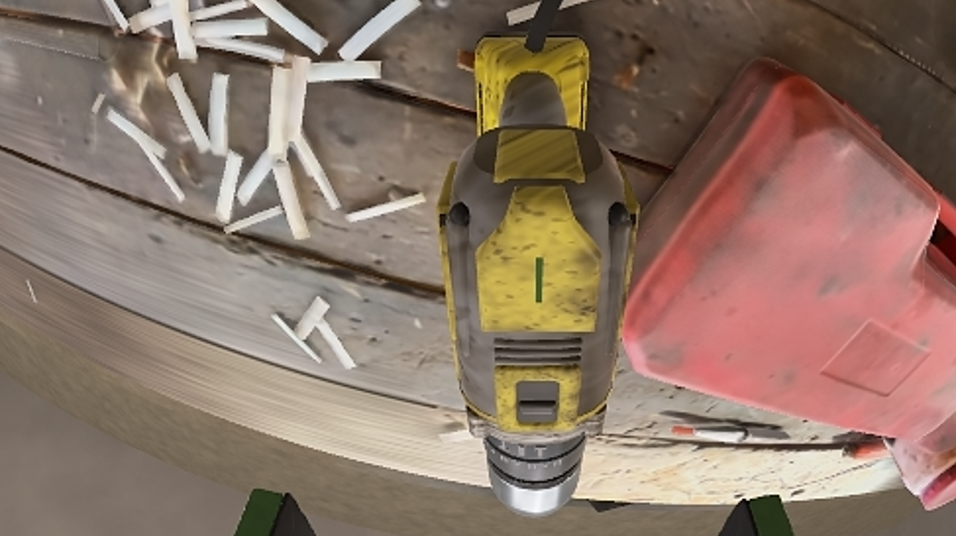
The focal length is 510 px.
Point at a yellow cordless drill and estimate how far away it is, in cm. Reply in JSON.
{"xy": [540, 179], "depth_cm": 11.8}
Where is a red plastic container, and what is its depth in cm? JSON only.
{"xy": [790, 213], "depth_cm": 27.6}
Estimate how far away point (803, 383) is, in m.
0.357
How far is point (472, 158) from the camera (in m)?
0.129
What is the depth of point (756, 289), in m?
0.305
